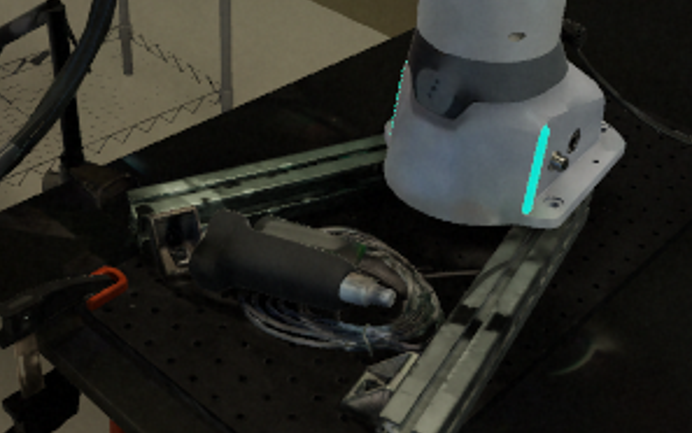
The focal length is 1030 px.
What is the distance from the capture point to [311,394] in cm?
73.9

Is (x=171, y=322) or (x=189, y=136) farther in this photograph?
(x=189, y=136)

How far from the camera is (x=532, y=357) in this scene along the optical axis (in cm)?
78.0

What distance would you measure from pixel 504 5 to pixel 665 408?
314 mm

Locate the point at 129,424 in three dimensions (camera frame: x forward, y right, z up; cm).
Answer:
(72.8, -15.1, -14.4)

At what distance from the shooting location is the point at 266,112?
1061mm

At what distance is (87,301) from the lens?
2.585ft

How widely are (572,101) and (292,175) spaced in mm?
242

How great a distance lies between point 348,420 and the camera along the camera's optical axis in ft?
2.368

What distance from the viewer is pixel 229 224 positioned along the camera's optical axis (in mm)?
804

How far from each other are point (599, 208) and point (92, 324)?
456mm

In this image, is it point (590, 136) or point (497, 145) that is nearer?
point (497, 145)

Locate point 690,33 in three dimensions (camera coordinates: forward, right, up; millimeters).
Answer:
(1263, 425, 226)

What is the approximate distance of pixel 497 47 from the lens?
0.740m

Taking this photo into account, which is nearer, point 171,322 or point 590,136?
point 171,322

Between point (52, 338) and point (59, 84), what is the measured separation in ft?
1.482

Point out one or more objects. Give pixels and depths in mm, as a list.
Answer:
- dark grey cylinder [241,254]: 781 mm

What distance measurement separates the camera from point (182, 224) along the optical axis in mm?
842
